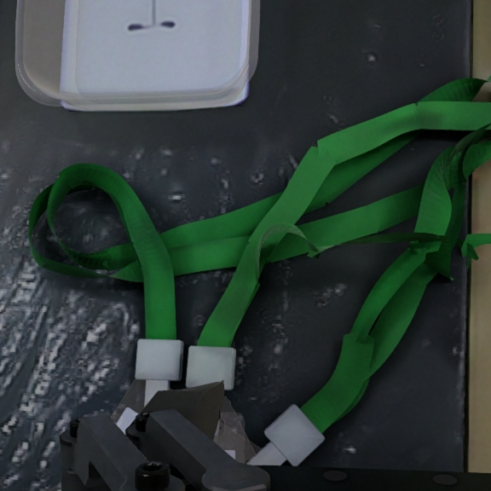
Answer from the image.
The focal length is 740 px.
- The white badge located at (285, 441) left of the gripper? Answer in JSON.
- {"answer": true}
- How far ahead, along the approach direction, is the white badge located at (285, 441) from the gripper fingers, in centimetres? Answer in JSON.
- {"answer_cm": 9.2}
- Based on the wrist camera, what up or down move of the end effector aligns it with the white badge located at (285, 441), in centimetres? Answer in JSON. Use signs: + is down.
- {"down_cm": 5.5}
